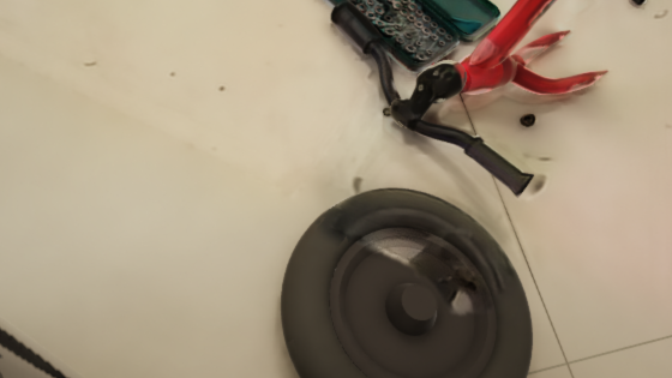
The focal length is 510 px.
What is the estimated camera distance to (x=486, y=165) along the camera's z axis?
0.639 m

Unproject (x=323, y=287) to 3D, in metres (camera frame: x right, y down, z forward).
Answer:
(-0.013, 0.104, 0.538)

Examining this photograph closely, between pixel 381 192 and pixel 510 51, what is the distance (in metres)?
0.279

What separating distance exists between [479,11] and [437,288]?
1.782 ft

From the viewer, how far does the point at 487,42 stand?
69.7cm

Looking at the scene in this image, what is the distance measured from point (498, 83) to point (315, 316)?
17.43 inches

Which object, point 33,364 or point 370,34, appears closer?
point 33,364

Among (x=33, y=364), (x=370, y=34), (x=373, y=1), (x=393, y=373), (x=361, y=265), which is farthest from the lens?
(x=373, y=1)

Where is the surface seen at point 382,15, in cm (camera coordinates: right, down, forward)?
(7.4, -27.9, 81.9)

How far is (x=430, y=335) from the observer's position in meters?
0.559

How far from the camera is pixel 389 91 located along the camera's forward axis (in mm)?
724

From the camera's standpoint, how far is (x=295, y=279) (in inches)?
21.10

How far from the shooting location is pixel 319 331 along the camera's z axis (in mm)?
510

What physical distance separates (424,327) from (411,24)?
498 mm

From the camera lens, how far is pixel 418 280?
59.0cm

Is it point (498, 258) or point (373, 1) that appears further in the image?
point (373, 1)

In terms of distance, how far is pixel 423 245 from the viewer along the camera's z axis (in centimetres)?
60.8
